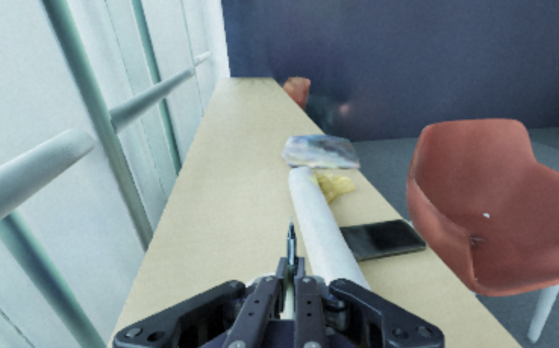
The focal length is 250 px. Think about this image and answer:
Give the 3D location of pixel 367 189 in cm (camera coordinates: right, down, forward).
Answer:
(21.0, 3.9, 55.5)

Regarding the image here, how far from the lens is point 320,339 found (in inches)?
3.42

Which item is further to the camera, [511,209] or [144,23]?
[144,23]

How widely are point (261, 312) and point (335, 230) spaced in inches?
10.72

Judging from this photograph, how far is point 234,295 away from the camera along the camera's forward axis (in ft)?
0.43

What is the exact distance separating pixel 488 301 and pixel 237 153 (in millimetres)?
1240

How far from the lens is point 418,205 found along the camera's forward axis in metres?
0.72

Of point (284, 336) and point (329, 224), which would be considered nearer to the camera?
point (284, 336)

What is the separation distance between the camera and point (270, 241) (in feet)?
1.41

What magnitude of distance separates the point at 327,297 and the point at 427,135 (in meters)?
0.92

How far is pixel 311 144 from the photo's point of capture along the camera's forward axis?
76.5 centimetres

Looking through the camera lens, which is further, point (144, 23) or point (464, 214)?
point (144, 23)

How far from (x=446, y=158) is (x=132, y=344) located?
3.653 feet

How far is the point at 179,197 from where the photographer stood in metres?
0.56

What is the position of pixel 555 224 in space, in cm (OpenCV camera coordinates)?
(93.9, 17.5, 72.9)

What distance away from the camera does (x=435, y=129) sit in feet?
2.84

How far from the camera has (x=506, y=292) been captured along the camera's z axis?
0.59 meters
